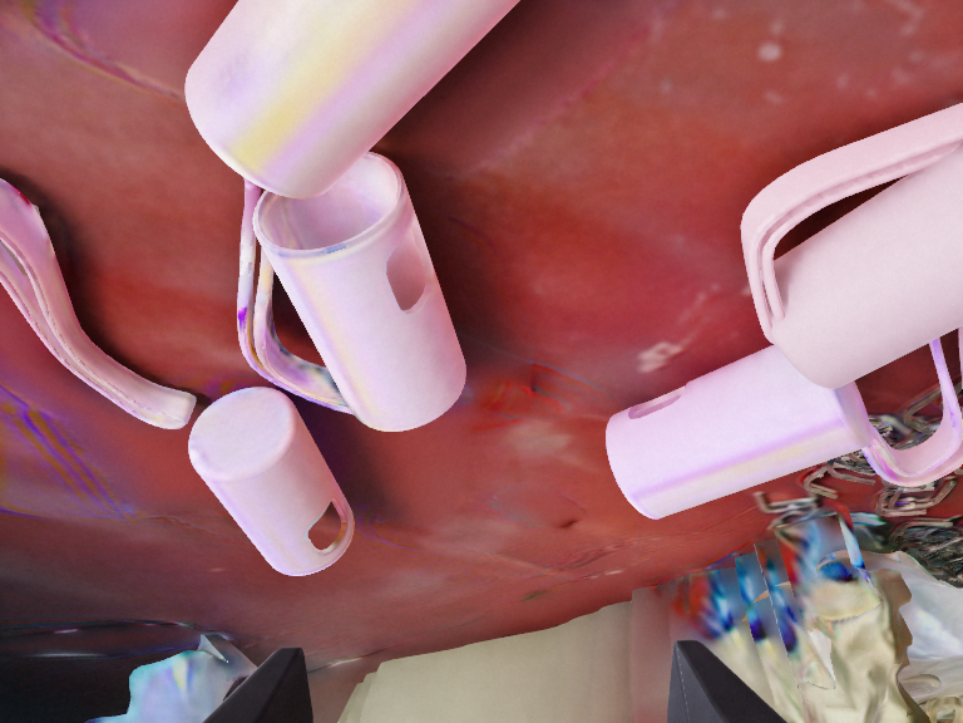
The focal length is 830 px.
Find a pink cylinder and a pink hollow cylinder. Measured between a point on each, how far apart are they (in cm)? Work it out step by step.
Pink cylinder: at (825, 324), depth ≈ 16.6 cm
Pink hollow cylinder: at (378, 296), depth ≈ 16.3 cm
Difference across the image ≈ 9.0 cm
Depth difference = 16.6 - 16.3 = 0.3 cm
Straight-line distance = sqrt(difference across the image^2 + depth difference^2) = sqrt(9.0^2 + 0.3^2) = 9.0 cm
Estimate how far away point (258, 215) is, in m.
0.16
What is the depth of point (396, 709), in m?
0.38
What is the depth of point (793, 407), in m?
0.19
